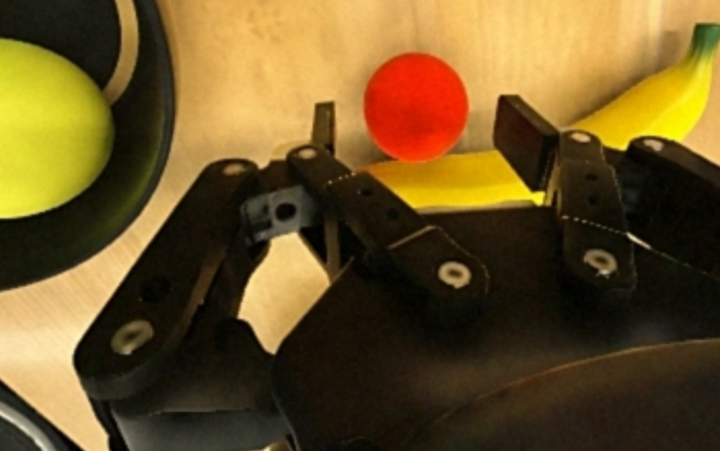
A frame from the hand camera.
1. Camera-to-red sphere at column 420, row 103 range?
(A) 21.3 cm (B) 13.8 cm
(B) 13.8 cm
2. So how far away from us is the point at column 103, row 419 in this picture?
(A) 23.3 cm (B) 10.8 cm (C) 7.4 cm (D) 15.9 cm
(C) 7.4 cm
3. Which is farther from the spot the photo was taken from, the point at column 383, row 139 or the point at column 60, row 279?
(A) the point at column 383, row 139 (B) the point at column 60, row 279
(B) the point at column 60, row 279
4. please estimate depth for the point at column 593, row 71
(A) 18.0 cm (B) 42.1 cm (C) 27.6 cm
(A) 18.0 cm
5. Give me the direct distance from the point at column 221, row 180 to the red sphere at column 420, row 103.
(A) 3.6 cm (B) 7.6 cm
(B) 7.6 cm
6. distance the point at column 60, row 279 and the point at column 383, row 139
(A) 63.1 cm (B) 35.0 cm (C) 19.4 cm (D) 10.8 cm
(C) 19.4 cm
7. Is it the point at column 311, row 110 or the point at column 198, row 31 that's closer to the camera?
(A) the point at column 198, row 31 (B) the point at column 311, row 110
(A) the point at column 198, row 31
